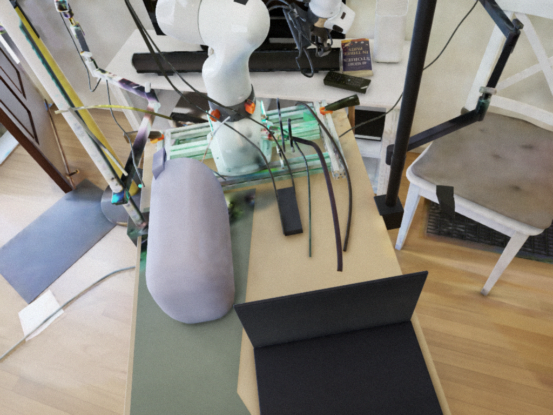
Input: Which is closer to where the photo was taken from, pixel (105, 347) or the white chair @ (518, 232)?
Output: That would be the white chair @ (518, 232).
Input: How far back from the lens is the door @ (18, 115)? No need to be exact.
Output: It's 1.9 m away.
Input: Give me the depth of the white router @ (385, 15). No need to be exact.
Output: I'd say 1.4 m.
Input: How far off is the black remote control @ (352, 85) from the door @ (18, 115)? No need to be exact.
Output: Just about 1.5 m.
